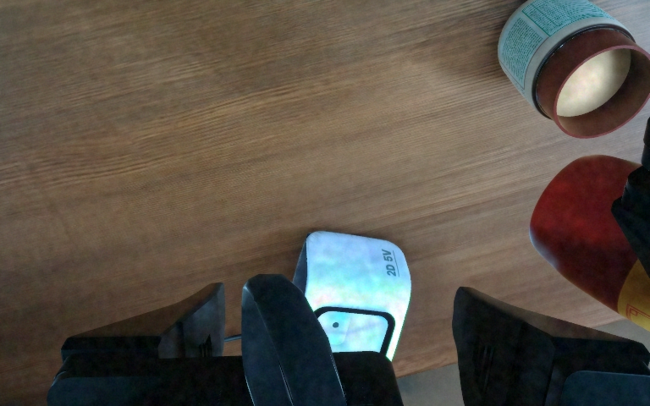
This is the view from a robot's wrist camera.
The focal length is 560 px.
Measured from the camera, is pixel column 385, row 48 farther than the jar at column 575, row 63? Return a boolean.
True

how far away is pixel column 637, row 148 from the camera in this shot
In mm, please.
456

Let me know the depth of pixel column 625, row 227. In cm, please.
17.1

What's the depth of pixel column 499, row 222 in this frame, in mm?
489

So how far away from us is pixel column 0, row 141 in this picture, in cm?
37.3

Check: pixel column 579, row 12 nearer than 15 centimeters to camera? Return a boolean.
False

